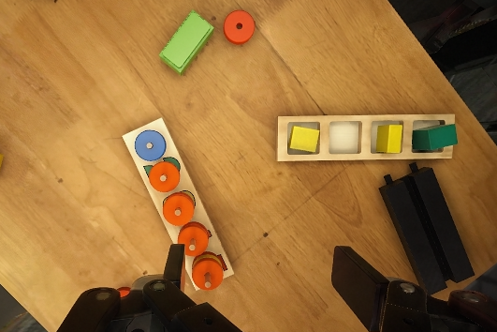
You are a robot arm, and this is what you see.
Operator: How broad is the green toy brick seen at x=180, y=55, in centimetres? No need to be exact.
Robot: 3 cm
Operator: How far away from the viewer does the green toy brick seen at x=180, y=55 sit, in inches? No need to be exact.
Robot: 14 in
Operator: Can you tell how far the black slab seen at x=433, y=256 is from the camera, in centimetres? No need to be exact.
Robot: 39 cm
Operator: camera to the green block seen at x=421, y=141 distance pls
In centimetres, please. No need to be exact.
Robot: 37 cm
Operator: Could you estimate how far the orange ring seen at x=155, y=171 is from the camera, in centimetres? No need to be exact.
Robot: 37 cm
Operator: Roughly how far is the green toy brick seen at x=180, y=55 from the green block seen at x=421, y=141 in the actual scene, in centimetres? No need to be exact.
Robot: 30 cm
